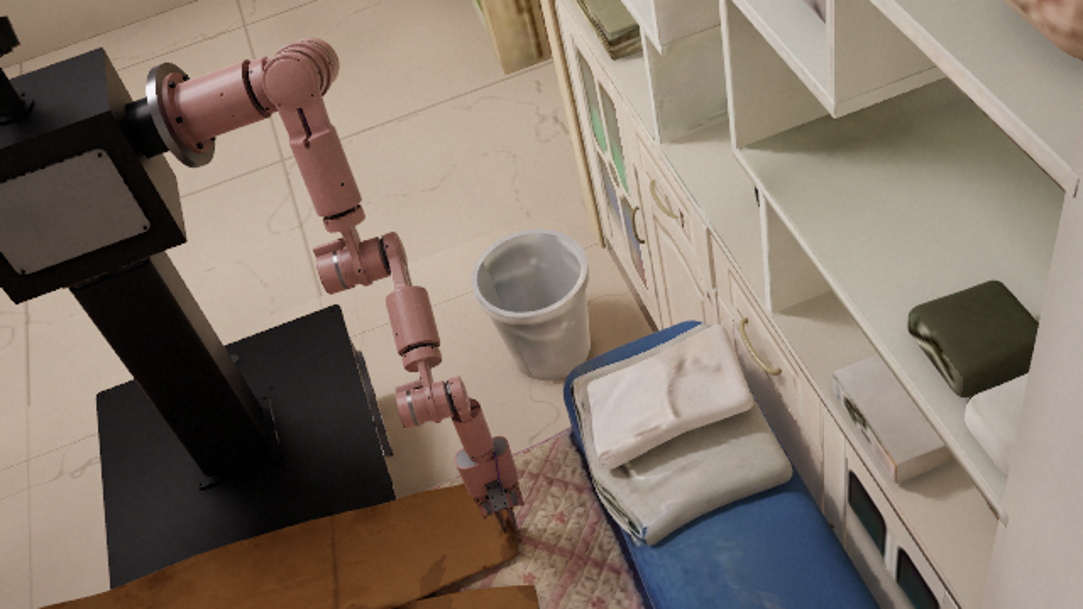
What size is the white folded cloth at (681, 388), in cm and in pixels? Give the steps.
Real size ≈ 25.1 cm
Opposite edges: (592, 428), (739, 364)
Apparent size = √((739 - 592)² + (428 - 364)²) = 160 px
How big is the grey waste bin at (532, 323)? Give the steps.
Real size ≈ 35.4 cm
Opposite edges: (528, 230), (532, 378)
Apparent size = √((532 - 528)² + (378 - 230)²) = 148 px
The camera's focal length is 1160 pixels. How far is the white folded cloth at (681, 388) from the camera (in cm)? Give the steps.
Depth = focal length · real size / apparent size = 1160 · 25.1 / 160 = 182.0 cm
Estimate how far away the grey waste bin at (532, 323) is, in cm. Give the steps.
Depth = focal length · real size / apparent size = 1160 · 35.4 / 148 = 277.5 cm
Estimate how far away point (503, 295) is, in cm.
277.0
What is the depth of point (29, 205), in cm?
174.4
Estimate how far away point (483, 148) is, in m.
3.376
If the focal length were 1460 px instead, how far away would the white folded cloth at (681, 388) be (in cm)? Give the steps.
Depth = focal length · real size / apparent size = 1460 · 25.1 / 160 = 229.0 cm
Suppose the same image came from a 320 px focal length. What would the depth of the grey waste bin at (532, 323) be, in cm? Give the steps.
Depth = focal length · real size / apparent size = 320 · 35.4 / 148 = 76.5 cm
